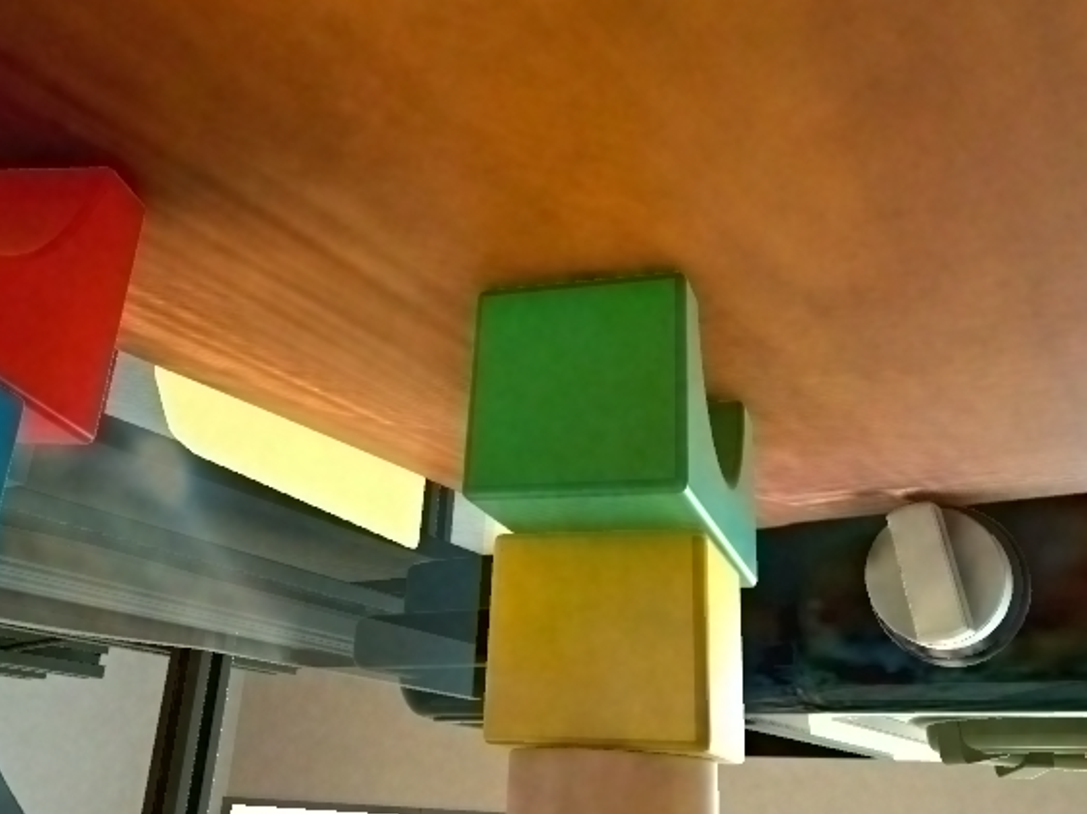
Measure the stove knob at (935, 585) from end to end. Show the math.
Physical size: about 2.9 cm
Edges: (908, 639), (970, 516)
Size in pixels = sqrt((970 - 908)^2 + (639 - 516)^2) = 138 px
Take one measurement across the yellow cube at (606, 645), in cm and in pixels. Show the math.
Physical size: about 3.7 cm
Edges: (487, 645), (740, 645)
Size in pixels = 740 - 487 = 253 px
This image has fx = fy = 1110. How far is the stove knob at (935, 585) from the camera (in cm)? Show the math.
Distance = focal length * physical size / size in pixels = 1110 * 2.9 / 138 = 23.3 cm
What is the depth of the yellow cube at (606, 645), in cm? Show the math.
Distance = focal length * physical size / size in pixels = 1110 * 3.7 / 253 = 16.2 cm
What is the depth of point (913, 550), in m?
0.233
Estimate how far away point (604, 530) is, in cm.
15.6
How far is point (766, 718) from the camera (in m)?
0.274
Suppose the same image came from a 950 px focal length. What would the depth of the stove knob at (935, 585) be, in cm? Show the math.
Distance = focal length * physical size / size in pixels = 950 * 2.9 / 138 = 20.0 cm
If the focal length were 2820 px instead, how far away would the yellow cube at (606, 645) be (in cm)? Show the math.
Distance = focal length * physical size / size in pixels = 2820 * 3.7 / 253 = 41.2 cm
